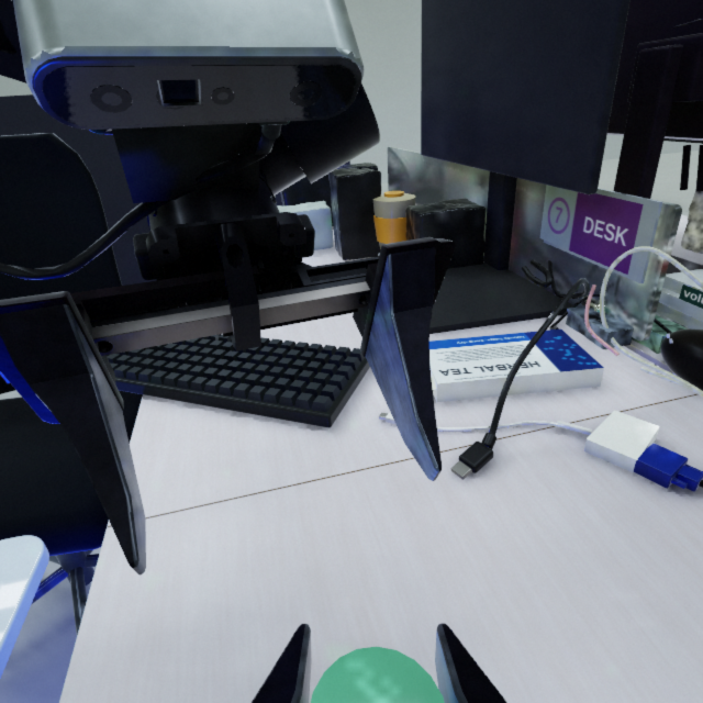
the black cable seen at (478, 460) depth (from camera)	0.409 m.
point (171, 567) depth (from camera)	0.347 m.
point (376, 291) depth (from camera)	0.184 m.
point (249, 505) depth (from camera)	0.395 m.
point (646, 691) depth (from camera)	0.256 m.
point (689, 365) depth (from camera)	0.496 m.
